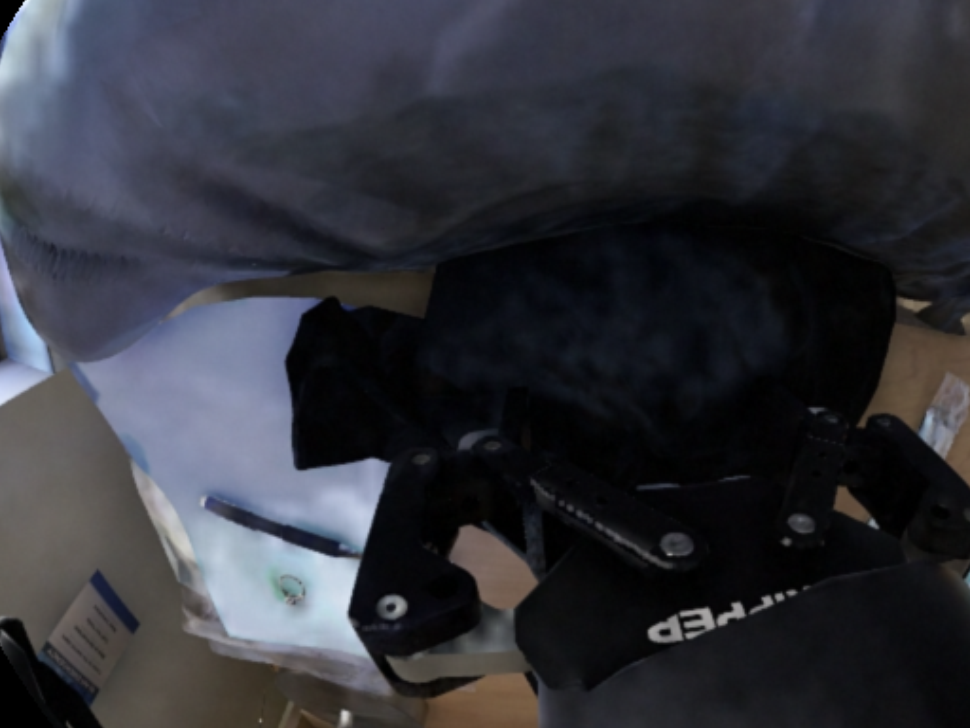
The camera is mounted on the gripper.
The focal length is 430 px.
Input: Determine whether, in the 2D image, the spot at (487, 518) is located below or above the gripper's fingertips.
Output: below
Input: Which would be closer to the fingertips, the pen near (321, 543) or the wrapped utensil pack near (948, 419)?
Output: the pen
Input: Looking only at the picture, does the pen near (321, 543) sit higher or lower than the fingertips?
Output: lower
